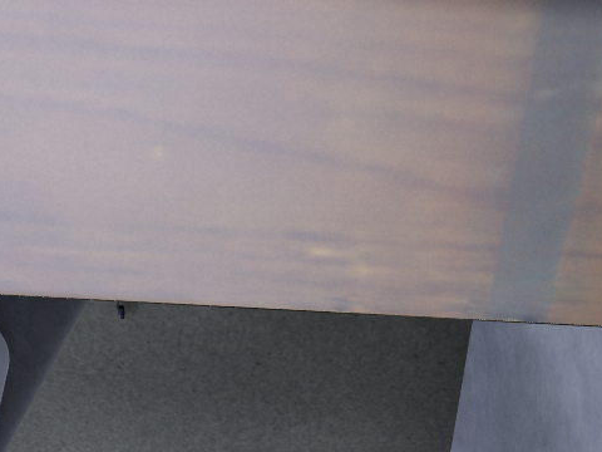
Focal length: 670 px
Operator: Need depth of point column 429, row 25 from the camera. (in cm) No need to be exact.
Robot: About 17 cm from the camera.
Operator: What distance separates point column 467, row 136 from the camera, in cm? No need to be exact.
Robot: I'd estimate 18 cm.
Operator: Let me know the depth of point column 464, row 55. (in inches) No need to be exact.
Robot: About 7 in from the camera.
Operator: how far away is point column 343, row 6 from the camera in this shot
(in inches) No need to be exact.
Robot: About 7 in from the camera.
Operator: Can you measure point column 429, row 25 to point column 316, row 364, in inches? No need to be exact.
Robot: It's about 49 in.
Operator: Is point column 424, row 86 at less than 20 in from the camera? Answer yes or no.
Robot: Yes.
